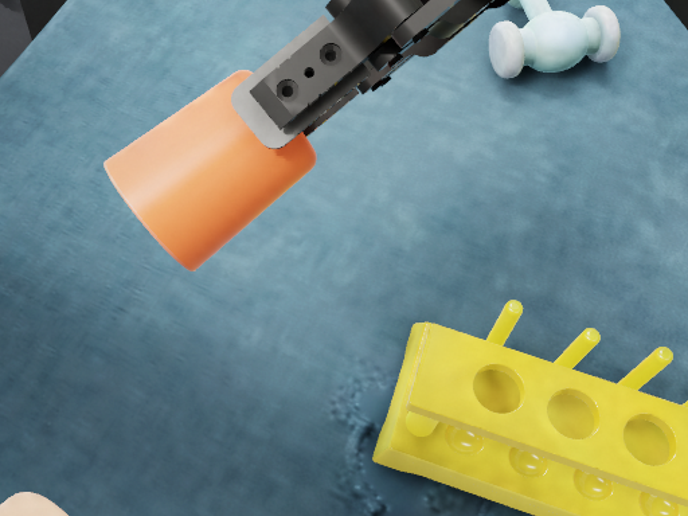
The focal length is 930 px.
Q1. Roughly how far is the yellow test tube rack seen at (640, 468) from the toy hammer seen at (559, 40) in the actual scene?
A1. 0.275 m.

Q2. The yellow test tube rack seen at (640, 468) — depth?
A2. 0.383 m.

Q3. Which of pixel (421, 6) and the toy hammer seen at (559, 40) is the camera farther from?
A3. The toy hammer seen at (559, 40).

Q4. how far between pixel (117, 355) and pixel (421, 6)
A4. 0.290 m.

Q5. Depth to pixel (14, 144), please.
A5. 0.523 m.

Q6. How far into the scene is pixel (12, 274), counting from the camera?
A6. 0.487 m.

